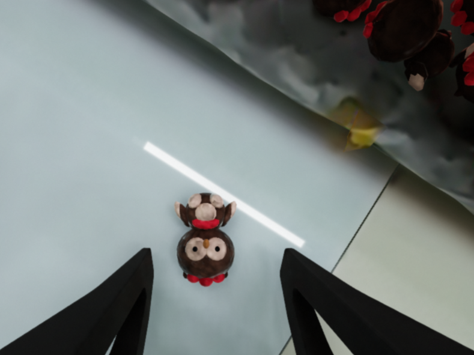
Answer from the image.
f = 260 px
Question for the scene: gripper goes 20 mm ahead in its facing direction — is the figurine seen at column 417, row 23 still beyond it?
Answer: yes
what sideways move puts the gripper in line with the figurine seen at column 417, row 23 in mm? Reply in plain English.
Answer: 68 mm right to line up with the figurine seen at column 417, row 23.
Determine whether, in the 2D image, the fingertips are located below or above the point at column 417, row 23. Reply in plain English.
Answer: The fingertips appear below the point at column 417, row 23 in the 2D image.
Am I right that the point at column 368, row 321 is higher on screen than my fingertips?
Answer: No.
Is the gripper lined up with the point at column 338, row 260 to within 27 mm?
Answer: no
